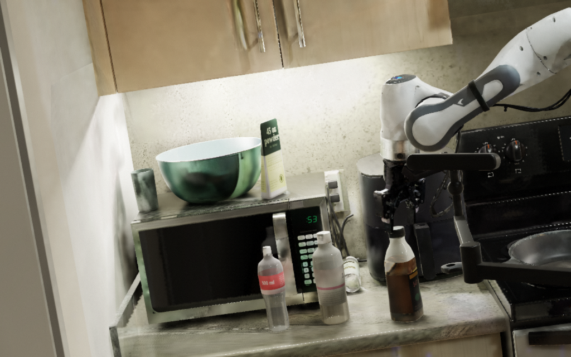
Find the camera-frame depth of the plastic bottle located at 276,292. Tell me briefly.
Looks like 8.4 feet.
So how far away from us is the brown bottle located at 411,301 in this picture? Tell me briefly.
8.2 feet or so.
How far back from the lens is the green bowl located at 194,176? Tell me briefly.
Approximately 8.8 feet.
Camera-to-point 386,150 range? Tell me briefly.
It's about 7.9 feet away.
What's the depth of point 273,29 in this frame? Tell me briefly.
It's roughly 8.7 feet from the lens.
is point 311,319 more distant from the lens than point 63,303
Yes.
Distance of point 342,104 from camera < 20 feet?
Yes.
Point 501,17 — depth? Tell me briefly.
Maybe 9.6 feet.
